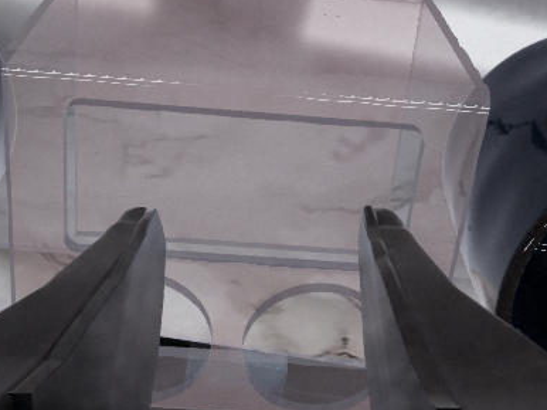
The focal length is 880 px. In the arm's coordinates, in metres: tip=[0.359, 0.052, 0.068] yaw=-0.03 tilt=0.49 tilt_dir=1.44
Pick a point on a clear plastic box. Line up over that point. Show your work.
Clear plastic box: pixel (243, 125)
Spot straight below the gripper: (258, 92)
Error right in the picture ~ -0.006 m
Error up in the picture ~ -0.041 m
Picture right, in the arm's axes = (cos(yaw), sin(yaw)) = (cos(-0.03), sin(-0.03)) = (1.000, -0.030)
Picture up, in the arm's axes = (-sin(yaw), cos(yaw)) = (0.030, 1.000)
Move = error right * picture right + error up * picture up = -0.006 * (1.000, -0.030) + (-0.041) * (0.030, 1.000) = (-0.007, -0.041) m
Target = tip + move = (0.359, 0.052) + (-0.007, -0.041) = (0.352, 0.011) m
Distance to move = sqrt((-0.007)**2 + (-0.041)**2) = 0.042 m
Lined up before the move (within 0.02 m)? 0.042 >= 0.02, so no
